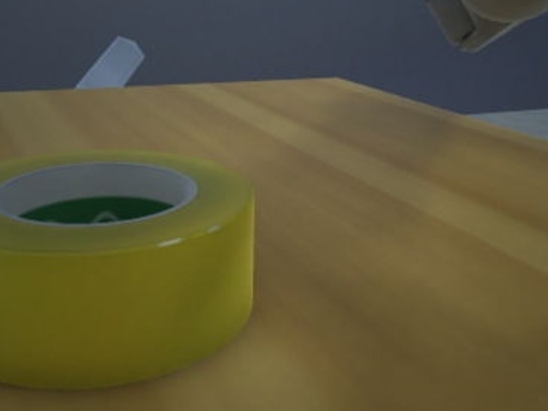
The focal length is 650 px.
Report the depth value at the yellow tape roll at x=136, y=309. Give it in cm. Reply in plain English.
Estimated at 22.7 cm.
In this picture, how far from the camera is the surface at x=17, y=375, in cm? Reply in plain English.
It's 23.2 cm away.
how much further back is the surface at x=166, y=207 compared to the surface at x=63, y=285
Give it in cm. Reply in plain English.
By about 9.2 cm.
